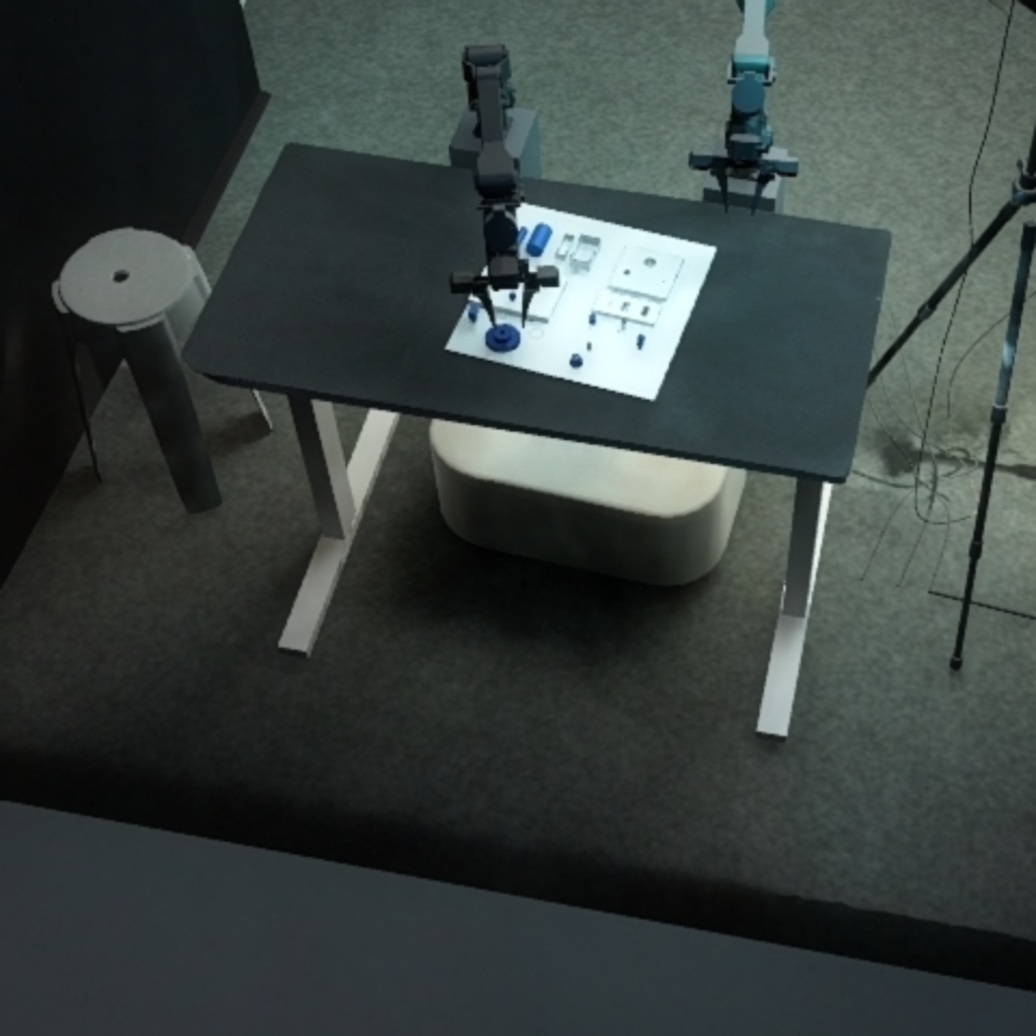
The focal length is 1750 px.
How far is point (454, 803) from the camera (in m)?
3.509
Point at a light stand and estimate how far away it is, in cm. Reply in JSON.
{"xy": [1024, 184], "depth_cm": 313.8}
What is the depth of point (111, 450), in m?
4.021
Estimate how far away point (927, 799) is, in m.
3.534
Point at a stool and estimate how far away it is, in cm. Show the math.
Position in the image: (156, 288)
Edge pixels: (116, 228), (180, 498)
Size in pixels = √((180 − 116)² + (498 − 228)²) = 277 px
Physical size ≈ 60.0 cm
Depth = focal length × physical size ÷ size in pixels = 1750 × 60.0 ÷ 277 = 379.1 cm
